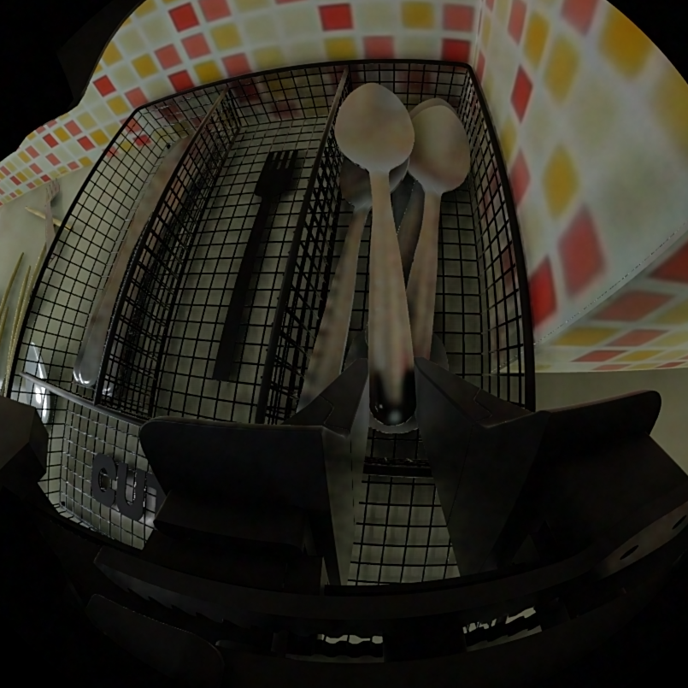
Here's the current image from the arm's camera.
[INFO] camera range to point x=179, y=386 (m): 0.154
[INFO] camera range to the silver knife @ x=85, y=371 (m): 0.149
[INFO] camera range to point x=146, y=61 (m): 0.137
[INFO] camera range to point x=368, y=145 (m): 0.143
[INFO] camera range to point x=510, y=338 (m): 0.114
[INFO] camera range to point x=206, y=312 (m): 0.163
